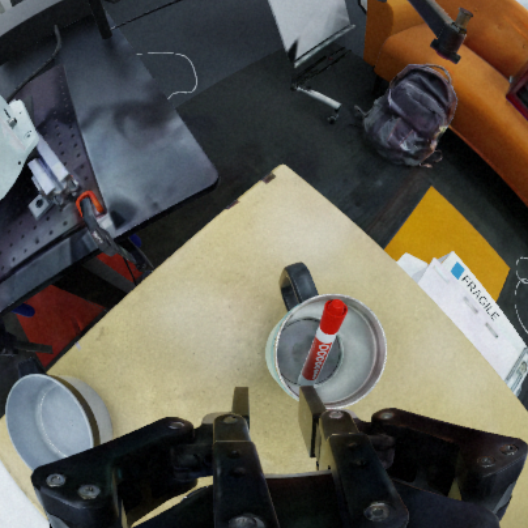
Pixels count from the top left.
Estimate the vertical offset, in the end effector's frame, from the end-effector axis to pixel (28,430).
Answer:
down 13.2 cm
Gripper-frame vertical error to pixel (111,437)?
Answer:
down 12.0 cm
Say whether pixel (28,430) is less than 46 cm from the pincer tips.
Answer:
yes
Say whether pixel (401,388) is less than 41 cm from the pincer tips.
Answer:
yes
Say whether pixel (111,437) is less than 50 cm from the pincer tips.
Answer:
yes
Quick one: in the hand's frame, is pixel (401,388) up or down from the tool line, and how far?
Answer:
down 6.9 cm
